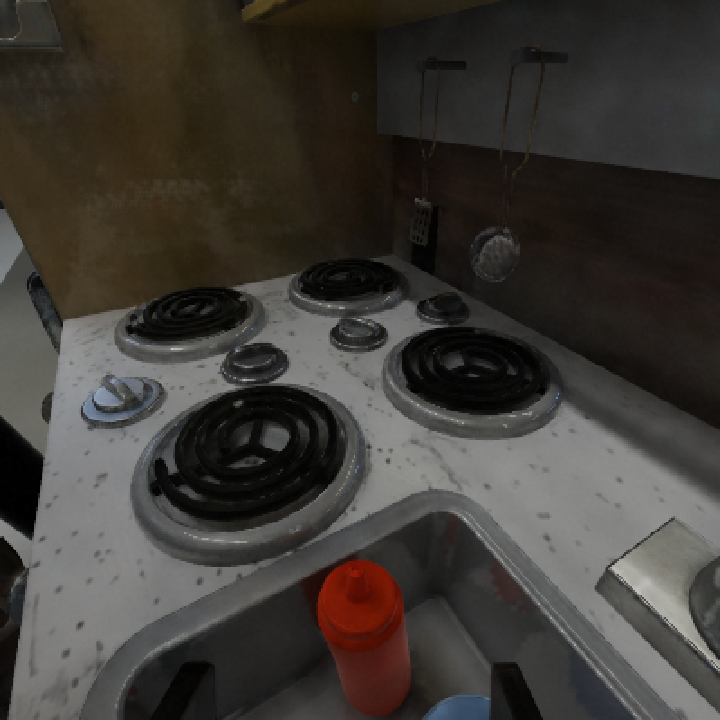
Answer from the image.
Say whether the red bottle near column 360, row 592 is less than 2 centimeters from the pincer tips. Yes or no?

no

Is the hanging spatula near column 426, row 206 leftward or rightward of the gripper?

Right for the hanging spatula near column 426, row 206.

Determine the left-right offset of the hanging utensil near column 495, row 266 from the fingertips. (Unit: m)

Estimate: 0.100 meters to the right.

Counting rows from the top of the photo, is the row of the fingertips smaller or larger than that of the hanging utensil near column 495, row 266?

The row number is larger for the fingertips.

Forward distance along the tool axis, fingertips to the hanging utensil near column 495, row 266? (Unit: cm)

Around 21.8 centimeters to go.

